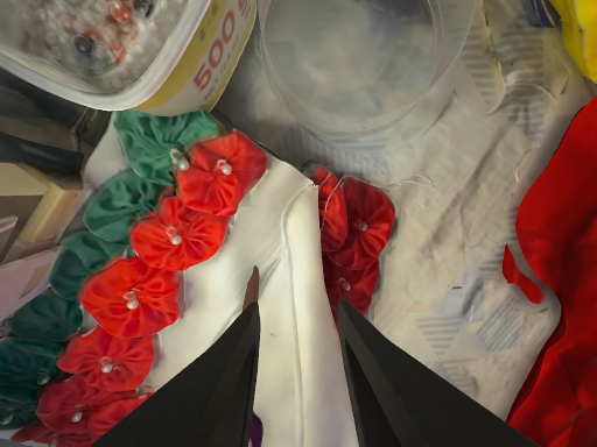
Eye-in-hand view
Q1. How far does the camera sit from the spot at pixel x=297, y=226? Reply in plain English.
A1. Somewhere near 17.4 cm.

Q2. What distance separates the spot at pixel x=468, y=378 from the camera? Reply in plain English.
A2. About 23.1 cm from the camera.

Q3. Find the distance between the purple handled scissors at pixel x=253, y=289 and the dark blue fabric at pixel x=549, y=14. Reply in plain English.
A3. I get 29.3 cm.

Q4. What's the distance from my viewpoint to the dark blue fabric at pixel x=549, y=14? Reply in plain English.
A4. Somewhere near 18.0 cm.

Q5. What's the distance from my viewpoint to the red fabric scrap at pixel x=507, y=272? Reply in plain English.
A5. About 20.7 cm.

